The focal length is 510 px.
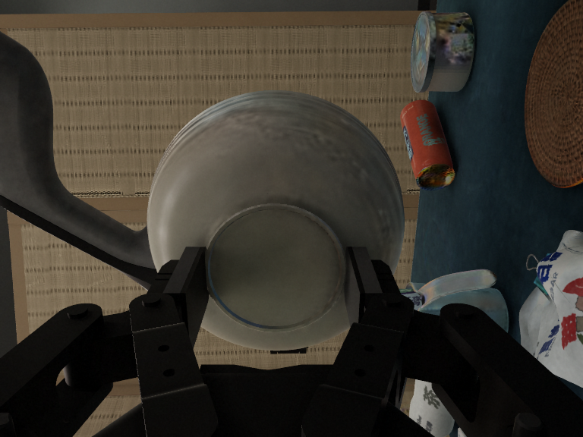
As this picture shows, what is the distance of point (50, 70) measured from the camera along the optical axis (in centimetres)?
130.2

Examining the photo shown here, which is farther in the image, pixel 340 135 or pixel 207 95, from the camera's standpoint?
pixel 207 95

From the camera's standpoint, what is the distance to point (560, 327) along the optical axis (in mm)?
340

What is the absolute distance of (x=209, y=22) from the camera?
4.213ft

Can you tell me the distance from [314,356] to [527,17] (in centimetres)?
107.2

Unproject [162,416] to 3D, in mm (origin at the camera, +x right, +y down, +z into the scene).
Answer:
(-23, 35, 88)

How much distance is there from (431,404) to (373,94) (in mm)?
845

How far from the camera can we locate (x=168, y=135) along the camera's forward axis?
52.20 inches

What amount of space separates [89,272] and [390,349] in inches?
54.56

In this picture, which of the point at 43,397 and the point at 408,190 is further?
the point at 408,190

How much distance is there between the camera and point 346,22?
4.218 feet

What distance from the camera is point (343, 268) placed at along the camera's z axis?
0.180 meters

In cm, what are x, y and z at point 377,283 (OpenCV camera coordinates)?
(2.6, 2.0, 15.2)

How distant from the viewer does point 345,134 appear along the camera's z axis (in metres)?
0.193

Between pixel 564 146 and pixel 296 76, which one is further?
pixel 296 76

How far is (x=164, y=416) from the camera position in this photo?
3.48 inches
